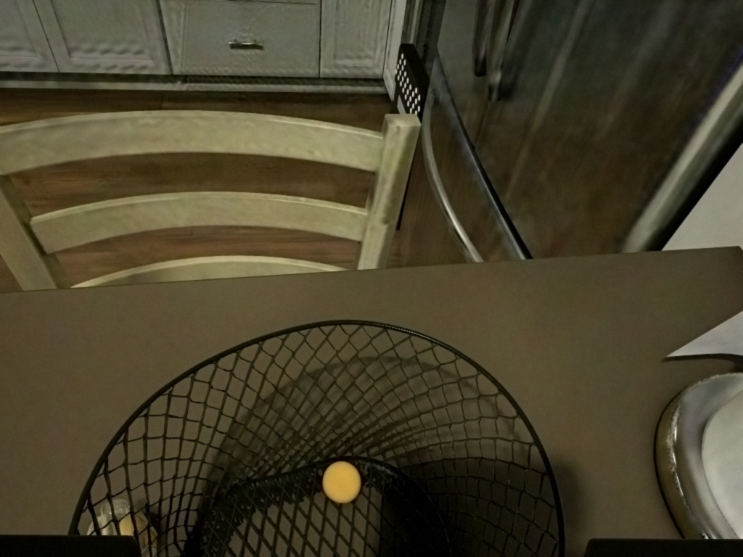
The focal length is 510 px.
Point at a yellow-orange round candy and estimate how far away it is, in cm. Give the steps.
Location: (335, 479)
Endpoints: (341, 461), (341, 503)
Span in the image = 503 − 461 = 42 px
True span ≈ 2.4 cm
Distance from the camera = focal length × true span ÷ span in the image = 510 × 2.4 ÷ 42 = 29.1 cm
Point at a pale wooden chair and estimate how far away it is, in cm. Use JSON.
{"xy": [245, 135], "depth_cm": 56.1}
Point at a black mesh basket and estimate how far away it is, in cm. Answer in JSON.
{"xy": [222, 510], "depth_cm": 29.9}
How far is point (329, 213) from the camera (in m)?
0.62
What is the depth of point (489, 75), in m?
0.82
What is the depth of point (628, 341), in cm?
41.9
